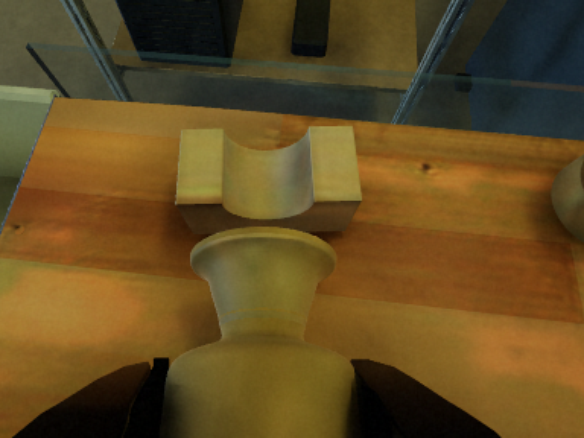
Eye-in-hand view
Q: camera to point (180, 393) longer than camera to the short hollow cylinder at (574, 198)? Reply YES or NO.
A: NO.
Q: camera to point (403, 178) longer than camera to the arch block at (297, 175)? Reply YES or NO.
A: YES.
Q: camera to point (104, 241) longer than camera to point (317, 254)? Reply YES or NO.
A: YES.
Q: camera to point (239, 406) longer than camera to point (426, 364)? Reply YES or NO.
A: NO.
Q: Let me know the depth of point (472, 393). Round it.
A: Around 13cm.
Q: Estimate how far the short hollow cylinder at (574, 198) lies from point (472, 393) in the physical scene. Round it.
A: Around 8cm.
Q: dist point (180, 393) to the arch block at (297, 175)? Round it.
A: Around 8cm.
